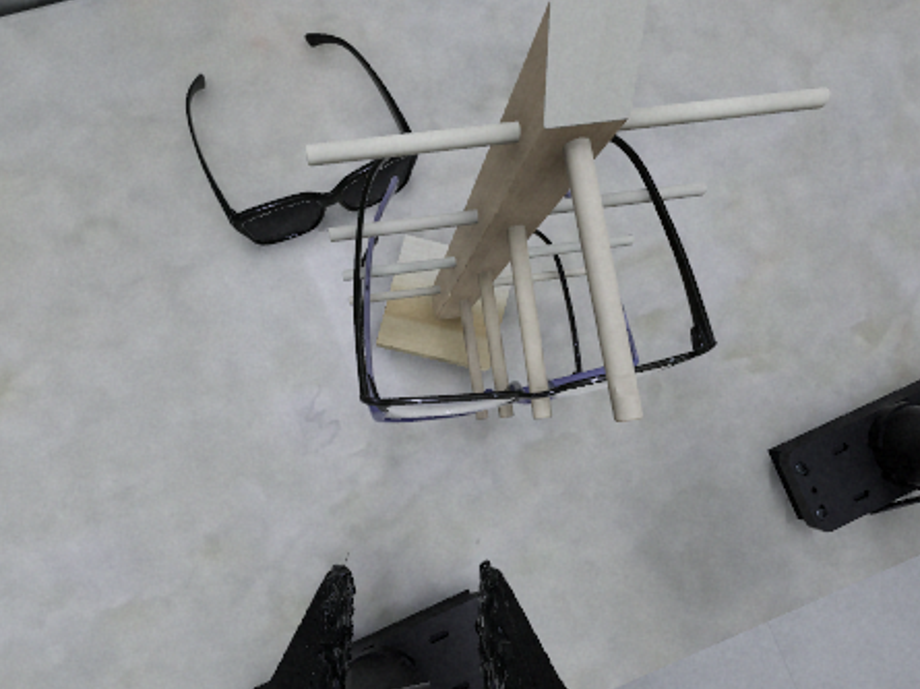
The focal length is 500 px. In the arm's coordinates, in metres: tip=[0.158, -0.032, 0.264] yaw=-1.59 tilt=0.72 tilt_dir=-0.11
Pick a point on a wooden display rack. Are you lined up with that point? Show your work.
Wooden display rack: at (577, 87)
Spot straight below the gripper: (385, 470)
Offset right in the image ~ 0.044 m
Offset up in the image ~ 0.125 m
Image right, in the arm's axes = (cos(yaw), sin(yaw)) = (cos(-1.59), sin(-1.59)) = (-0.019, -1.000)
Image up, in the arm's axes = (-sin(yaw), cos(yaw)) = (1.000, -0.019)
Move = offset right * image right + offset up * image up = 0.044 * (-0.019, -1.000) + 0.125 * (1.000, -0.019) = (0.124, -0.046) m
Goal = tip + move = (0.158, -0.032) + (0.124, -0.046) = (0.282, -0.078) m
Distance to move = sqrt(0.124**2 + (-0.046)**2) = 0.132 m
Lined up (within 0.02 m)? 0.132 >= 0.02, so no
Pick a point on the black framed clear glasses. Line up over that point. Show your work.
Black framed clear glasses: at (462, 400)
Spot straight below the gripper: (385, 470)
Offset right in the image ~ 0.023 m
Offset up in the image ~ 0.045 m
Image right, in the arm's axes = (cos(yaw), sin(yaw)) = (cos(-1.59), sin(-1.59)) = (-0.019, -1.000)
Image up, in the arm's axes = (-sin(yaw), cos(yaw)) = (1.000, -0.019)
Move = offset right * image right + offset up * image up = 0.023 * (-0.019, -1.000) + 0.045 * (1.000, -0.019) = (0.045, -0.024) m
Goal = tip + move = (0.158, -0.032) + (0.045, -0.024) = (0.203, -0.056) m
Distance to move = sqrt(0.045**2 + (-0.024)**2) = 0.051 m
Lined up before moving (within 0.02 m)? 0.051 >= 0.02, so no
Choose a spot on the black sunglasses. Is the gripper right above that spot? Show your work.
Black sunglasses: at (298, 218)
Spot straight below the gripper: (385, 470)
Offset right in the image ~ -0.067 m
Offset up in the image ~ 0.193 m
Image right, in the arm's axes = (cos(yaw), sin(yaw)) = (cos(-1.59), sin(-1.59)) = (-0.019, -1.000)
Image up, in the arm's axes = (-sin(yaw), cos(yaw)) = (1.000, -0.019)
Move = offset right * image right + offset up * image up = -0.067 * (-0.019, -1.000) + 0.193 * (1.000, -0.019) = (0.194, 0.063) m
Goal = tip + move = (0.158, -0.032) + (0.194, 0.063) = (0.352, 0.031) m
Distance to move = sqrt(0.194**2 + 0.063**2) = 0.204 m
Lined up (within 0.02 m)? 0.204 >= 0.02, so no
